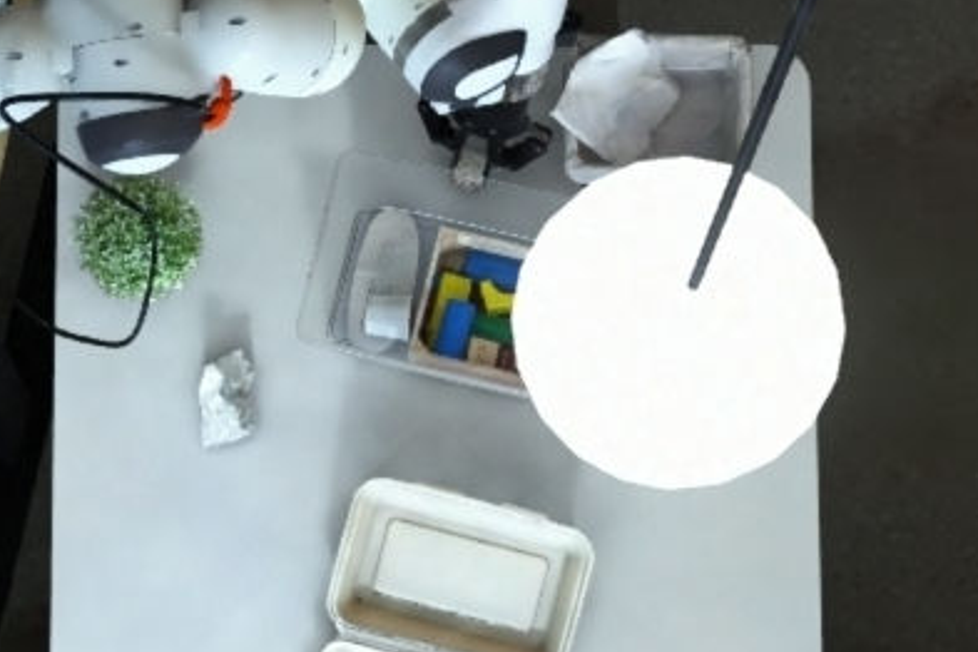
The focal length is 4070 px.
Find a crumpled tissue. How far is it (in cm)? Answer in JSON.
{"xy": [217, 411], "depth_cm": 403.0}
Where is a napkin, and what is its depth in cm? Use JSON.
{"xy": [615, 108], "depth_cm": 405.1}
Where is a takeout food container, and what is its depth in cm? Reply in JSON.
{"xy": [409, 628], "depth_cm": 399.7}
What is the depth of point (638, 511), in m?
4.029
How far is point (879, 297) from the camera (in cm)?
481.0
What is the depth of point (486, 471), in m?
4.039
